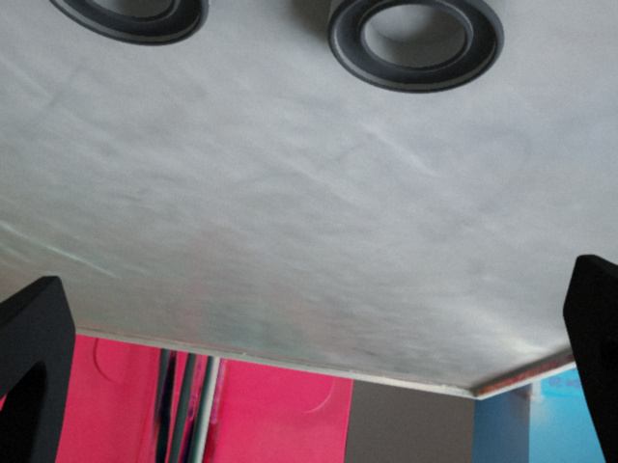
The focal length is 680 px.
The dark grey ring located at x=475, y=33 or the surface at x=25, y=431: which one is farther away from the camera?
The dark grey ring located at x=475, y=33
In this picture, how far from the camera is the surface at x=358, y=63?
Approx. 12.3 inches
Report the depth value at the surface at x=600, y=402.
Approx. 4.4 inches
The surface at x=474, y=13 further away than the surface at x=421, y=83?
No
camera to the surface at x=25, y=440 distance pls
Approx. 4.1 inches
